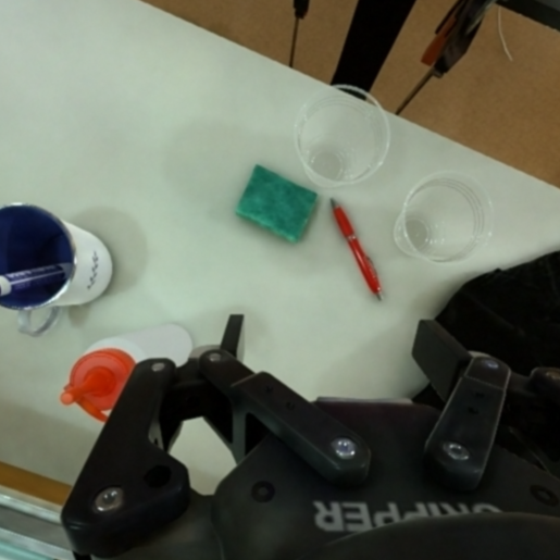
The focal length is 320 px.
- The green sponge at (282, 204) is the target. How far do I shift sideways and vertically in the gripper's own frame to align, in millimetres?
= left 19, then up 38
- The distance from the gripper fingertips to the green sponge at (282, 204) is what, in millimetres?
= 234
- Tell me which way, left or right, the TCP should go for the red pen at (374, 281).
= right
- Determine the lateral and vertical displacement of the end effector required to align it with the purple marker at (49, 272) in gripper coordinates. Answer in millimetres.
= left 263, then down 23
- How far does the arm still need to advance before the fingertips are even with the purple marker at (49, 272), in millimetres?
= 167
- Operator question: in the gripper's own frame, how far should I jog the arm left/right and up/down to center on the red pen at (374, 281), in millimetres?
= right 93, then down 47
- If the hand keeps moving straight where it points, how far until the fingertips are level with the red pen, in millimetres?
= 209
